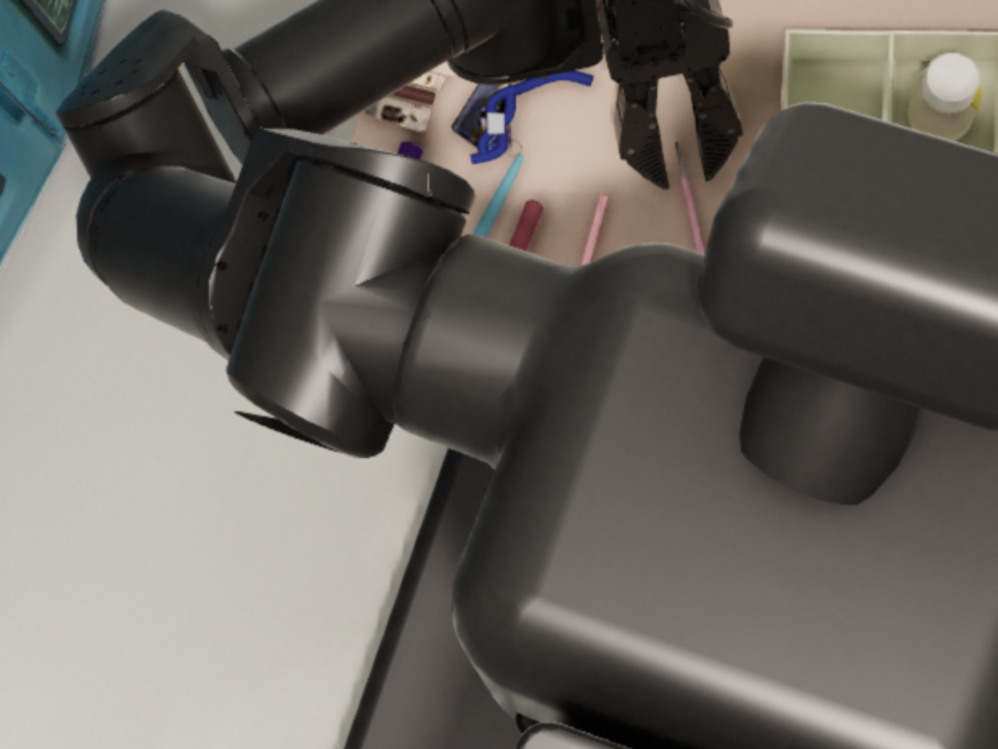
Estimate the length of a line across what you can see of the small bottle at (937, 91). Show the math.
Physical size ≈ 4.5 cm
Opposite edges: (914, 85), (980, 104)
Size in pixels = √((980 - 914)² + (104 - 85)²) = 69 px
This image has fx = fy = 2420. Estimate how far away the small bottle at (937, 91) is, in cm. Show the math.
Distance from the camera = focal length × physical size / size in pixels = 2420 × 4.5 / 69 = 157.8 cm
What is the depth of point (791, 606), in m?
1.019
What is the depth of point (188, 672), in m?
2.341
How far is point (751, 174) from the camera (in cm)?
98.2
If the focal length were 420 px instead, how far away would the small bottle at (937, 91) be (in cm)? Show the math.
Distance from the camera = focal length × physical size / size in pixels = 420 × 4.5 / 69 = 27.4 cm
